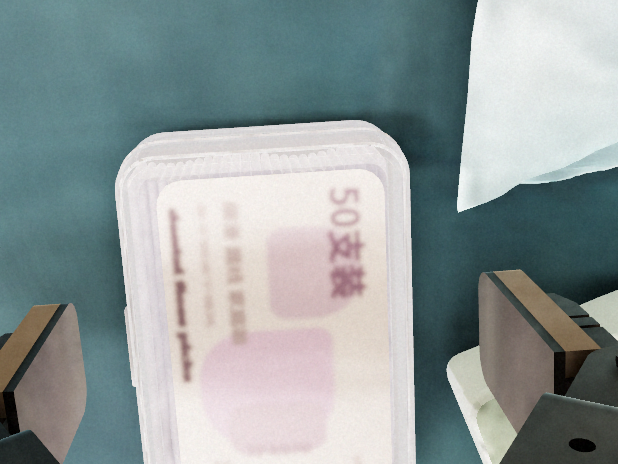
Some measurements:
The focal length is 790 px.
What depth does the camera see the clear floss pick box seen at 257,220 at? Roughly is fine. 0.15 m
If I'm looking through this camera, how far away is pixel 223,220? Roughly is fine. 0.15 m
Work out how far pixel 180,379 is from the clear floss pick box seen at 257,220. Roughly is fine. 0.04 m
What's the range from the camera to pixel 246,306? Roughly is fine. 0.16 m
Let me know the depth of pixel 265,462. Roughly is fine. 0.17 m
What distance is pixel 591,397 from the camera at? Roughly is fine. 0.10 m
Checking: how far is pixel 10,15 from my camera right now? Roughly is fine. 0.16 m
